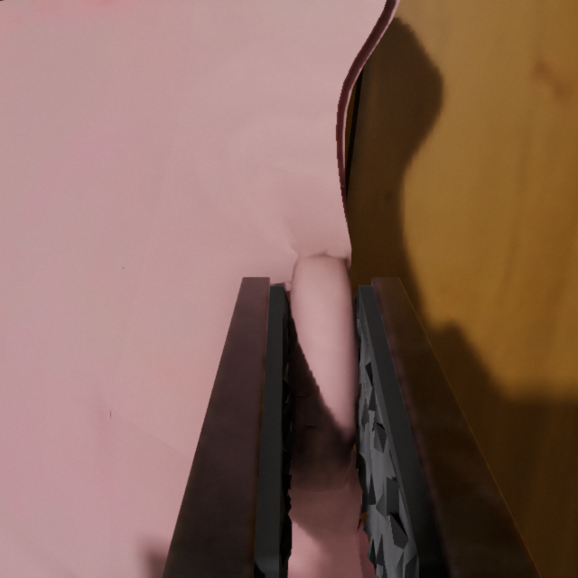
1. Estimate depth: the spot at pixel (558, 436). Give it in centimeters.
19.2 cm or so.
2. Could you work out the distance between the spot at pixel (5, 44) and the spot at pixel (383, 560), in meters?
About 0.159 m apart.
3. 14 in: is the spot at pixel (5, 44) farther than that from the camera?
Nope.
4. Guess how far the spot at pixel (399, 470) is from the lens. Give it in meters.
Looks like 0.062 m.
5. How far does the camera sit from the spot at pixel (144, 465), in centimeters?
Approximately 13.7 cm.
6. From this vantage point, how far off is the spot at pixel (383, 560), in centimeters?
Looks like 7.1 cm.
